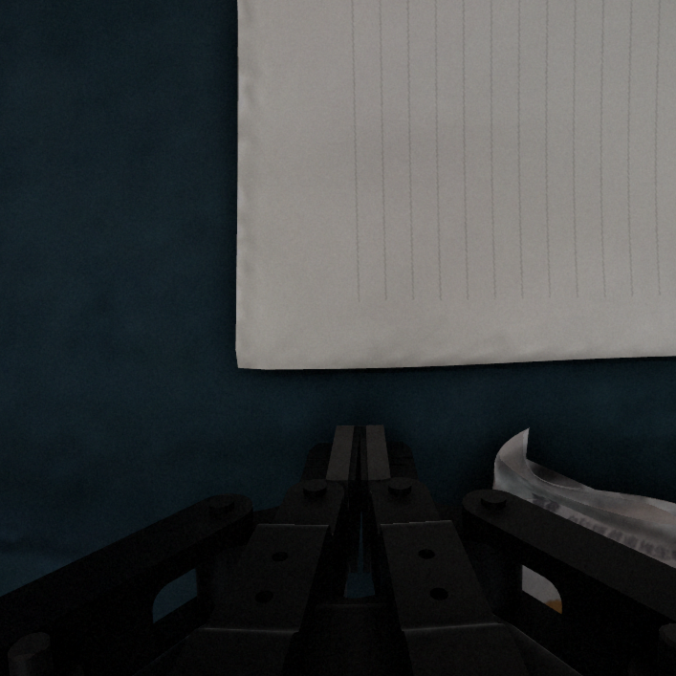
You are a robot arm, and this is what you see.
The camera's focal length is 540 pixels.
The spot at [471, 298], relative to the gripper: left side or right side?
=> Right.
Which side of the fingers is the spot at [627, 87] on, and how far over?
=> Right: 7.7 centimetres.
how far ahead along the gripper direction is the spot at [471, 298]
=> 1.4 centimetres.
